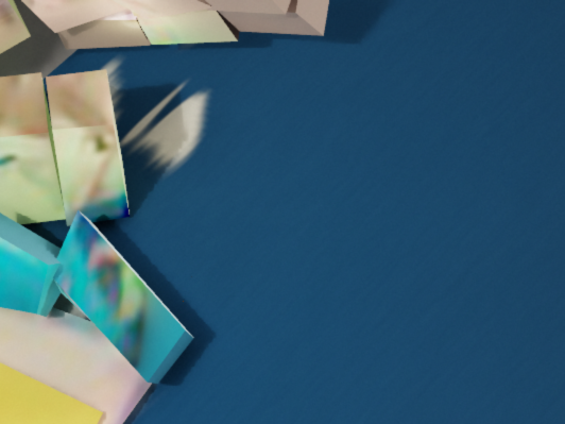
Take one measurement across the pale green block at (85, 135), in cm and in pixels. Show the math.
Physical size ≈ 10.0 cm
Opposite edges: (76, 73), (98, 220)
Size in pixels = √((98 - 76)² + (220 - 73)²) = 149 px
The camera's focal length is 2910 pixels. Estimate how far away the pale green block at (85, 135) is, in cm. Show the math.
Depth = focal length · physical size / size in pixels = 2910 · 10.0 / 149 = 195.3 cm
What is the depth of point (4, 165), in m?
1.920
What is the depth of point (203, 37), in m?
2.029
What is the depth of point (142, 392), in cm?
183.9
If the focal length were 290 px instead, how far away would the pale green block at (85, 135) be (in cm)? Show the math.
Depth = focal length · physical size / size in pixels = 290 · 10.0 / 149 = 19.5 cm
